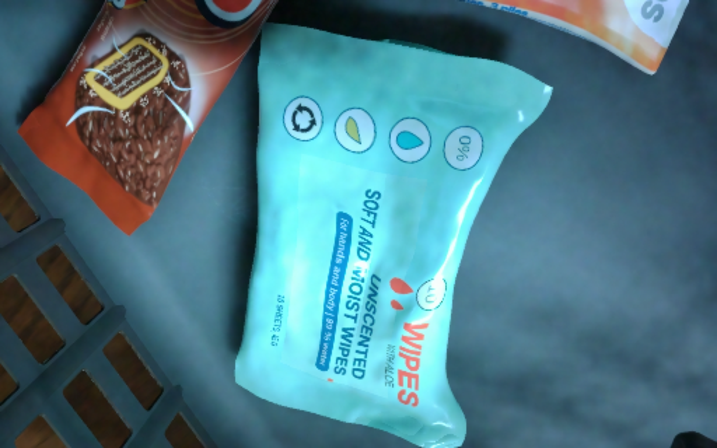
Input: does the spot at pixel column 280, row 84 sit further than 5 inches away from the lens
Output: yes
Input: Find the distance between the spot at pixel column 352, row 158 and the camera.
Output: about 7.9 inches
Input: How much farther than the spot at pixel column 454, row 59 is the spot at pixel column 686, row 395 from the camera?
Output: about 2.1 inches
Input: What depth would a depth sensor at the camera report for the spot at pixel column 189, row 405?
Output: about 9.9 inches
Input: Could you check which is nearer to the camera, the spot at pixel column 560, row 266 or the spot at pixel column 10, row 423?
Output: the spot at pixel column 10, row 423
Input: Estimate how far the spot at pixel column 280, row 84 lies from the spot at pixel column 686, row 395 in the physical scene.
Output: about 6.9 inches
